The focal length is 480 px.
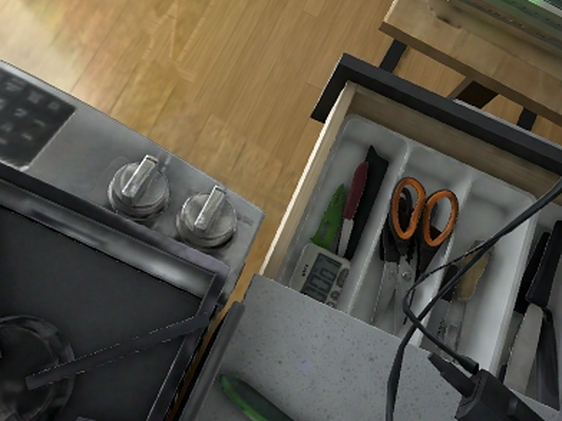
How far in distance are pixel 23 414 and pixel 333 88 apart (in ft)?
1.713

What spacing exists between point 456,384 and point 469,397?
0.011 m

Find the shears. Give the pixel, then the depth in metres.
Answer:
[386,284], 0.632 metres

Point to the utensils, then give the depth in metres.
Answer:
[536,298], 0.644 metres

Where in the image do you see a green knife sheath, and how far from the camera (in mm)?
(336, 215), 671 mm

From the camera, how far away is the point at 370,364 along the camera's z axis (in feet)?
1.540

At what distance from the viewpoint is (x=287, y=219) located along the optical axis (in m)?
0.571

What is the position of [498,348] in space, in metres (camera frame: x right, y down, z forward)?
(0.265, 0.169, 0.609)

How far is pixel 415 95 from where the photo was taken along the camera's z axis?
0.620 metres

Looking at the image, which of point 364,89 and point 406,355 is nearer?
point 406,355

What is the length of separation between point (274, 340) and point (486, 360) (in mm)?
303

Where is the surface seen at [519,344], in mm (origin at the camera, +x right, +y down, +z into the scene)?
(300, 169, 629)

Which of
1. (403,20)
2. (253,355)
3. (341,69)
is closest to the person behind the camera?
(253,355)

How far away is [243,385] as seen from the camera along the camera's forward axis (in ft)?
1.422

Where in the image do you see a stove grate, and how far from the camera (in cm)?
(202, 317), 41.6 cm

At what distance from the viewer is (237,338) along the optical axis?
1.495 ft

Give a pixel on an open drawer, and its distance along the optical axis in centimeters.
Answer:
[389,108], 64.1 centimeters

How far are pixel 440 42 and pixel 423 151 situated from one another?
0.877 ft

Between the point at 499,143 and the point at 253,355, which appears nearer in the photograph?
the point at 253,355

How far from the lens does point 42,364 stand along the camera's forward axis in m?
0.392

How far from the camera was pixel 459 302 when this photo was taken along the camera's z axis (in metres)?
0.670

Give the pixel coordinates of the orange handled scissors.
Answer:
[409,258]

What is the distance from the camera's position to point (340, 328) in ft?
1.556
